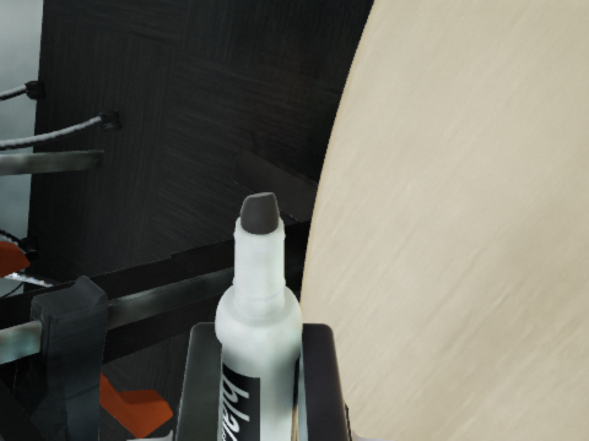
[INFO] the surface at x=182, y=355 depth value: 132 centimetres
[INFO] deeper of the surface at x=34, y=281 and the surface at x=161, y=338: the surface at x=34, y=281
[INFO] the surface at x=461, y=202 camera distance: 18 centimetres
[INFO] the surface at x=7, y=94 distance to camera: 143 centimetres
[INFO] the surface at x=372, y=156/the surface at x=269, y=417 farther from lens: the surface at x=372, y=156
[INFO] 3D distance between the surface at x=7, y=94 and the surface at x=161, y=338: 123 centimetres
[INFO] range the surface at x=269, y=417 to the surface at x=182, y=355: 128 centimetres
